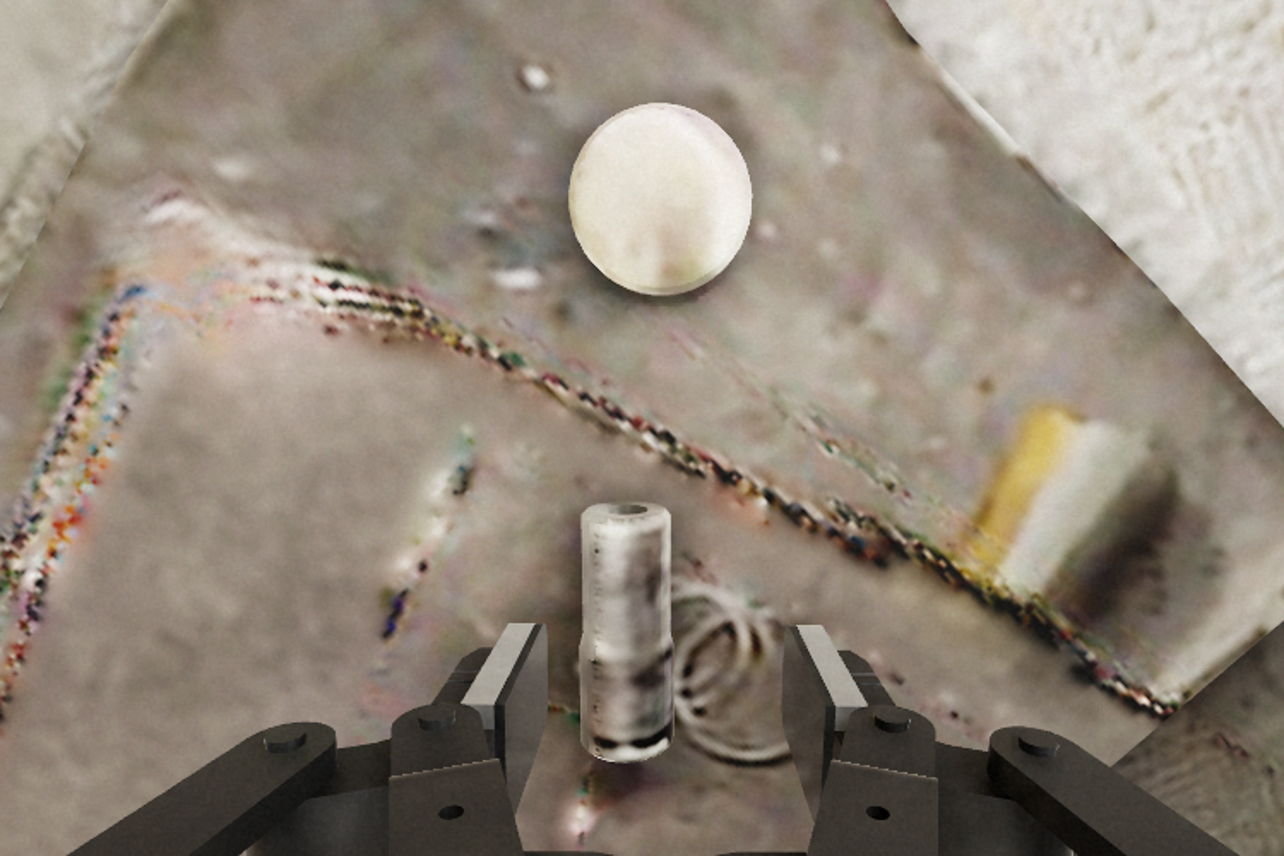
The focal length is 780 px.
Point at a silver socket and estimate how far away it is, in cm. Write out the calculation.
Location: (617, 654)
Edges: (626, 501), (626, 761)
Size in pixels = 761 - 501 = 260 px
Actual size ≈ 6.1 cm
Depth = focal length × actual size / size in pixels = 780 × 6.1 / 260 = 18.3 cm
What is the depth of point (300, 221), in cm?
18.0
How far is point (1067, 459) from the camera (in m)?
0.195
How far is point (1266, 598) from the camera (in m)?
0.203
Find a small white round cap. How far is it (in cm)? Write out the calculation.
Location: (661, 208)
Edges: (594, 132), (726, 265)
Size in pixels = √((726 - 594)² + (265 - 132)²) = 187 px
Actual size ≈ 4.0 cm
Depth = focal length × actual size / size in pixels = 780 × 4.0 / 187 = 16.7 cm
